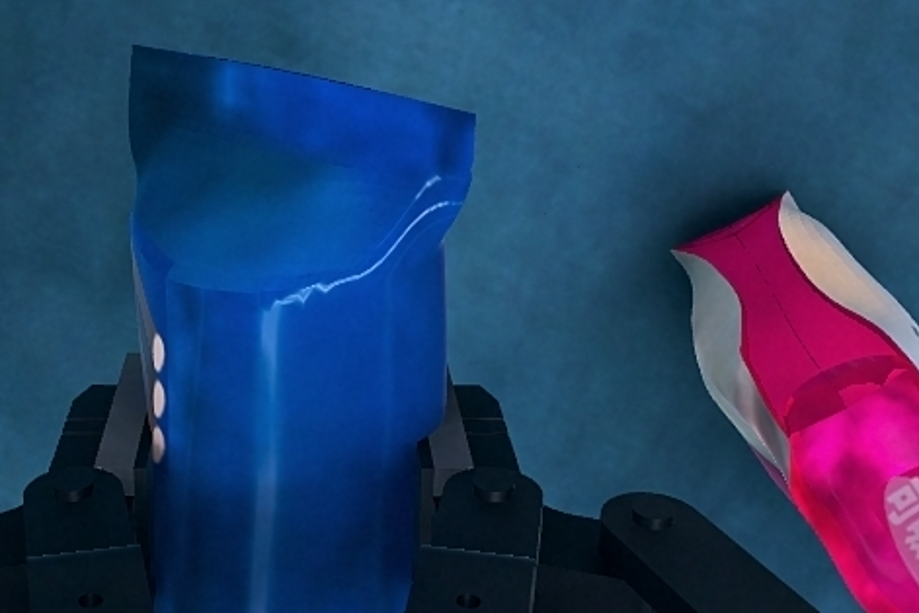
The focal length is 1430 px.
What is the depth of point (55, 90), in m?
0.302
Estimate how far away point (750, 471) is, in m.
0.337
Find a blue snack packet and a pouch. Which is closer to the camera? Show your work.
Blue snack packet: pixel (233, 164), depth ≈ 18.9 cm
Pouch: pixel (867, 377), depth ≈ 24.6 cm
Comparison: 18.9 < 24.6
Answer: blue snack packet
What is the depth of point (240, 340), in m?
0.174
